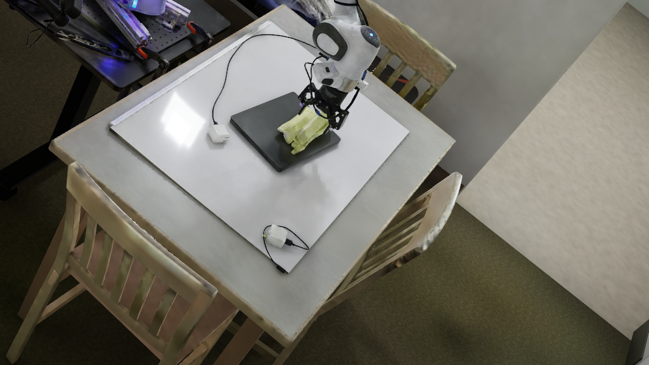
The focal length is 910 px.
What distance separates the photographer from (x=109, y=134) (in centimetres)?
232.9

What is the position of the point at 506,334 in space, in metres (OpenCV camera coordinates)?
(0.751, 0.629, 3.771)

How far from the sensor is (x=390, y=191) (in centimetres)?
273.9

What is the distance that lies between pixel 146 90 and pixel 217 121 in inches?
8.36

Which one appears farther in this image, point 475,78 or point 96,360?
point 475,78

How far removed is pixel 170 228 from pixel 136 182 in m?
0.15

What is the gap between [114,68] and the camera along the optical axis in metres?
2.55

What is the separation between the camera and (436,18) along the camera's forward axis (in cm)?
386.7

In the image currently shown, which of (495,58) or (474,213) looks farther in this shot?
(474,213)

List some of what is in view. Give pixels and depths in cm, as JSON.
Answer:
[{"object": "whiteboard", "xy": [304, 210], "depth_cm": 248.6}, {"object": "white charger", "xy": [274, 239], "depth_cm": 232.1}, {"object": "chair", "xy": [405, 47], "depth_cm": 319.2}]

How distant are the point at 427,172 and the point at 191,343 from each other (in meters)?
0.96

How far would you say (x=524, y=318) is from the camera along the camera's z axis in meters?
3.90

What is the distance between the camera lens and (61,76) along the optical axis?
138.86 inches

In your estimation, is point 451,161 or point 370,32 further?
point 451,161

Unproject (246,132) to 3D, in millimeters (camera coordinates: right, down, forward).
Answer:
(-217, -139, 2562)

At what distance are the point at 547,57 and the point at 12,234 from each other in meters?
2.18

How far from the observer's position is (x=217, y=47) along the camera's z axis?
9.208 ft

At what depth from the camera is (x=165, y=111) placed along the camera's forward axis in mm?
2475
